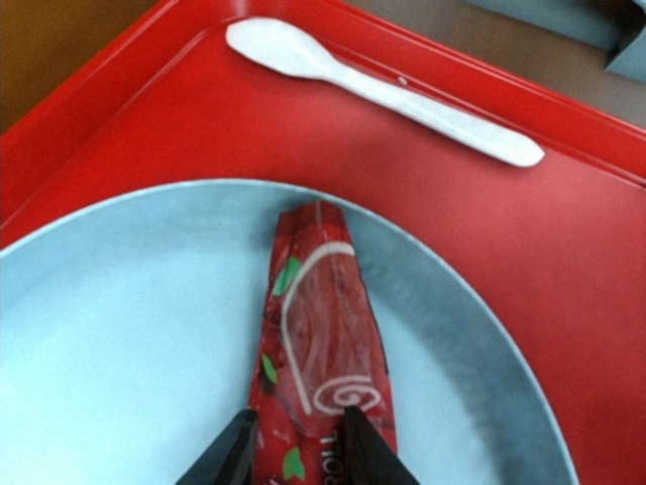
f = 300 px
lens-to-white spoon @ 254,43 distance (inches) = 5.5
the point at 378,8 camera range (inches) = 7.1
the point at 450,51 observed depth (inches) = 5.6
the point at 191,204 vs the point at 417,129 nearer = point at 191,204
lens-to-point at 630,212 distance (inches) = 5.4
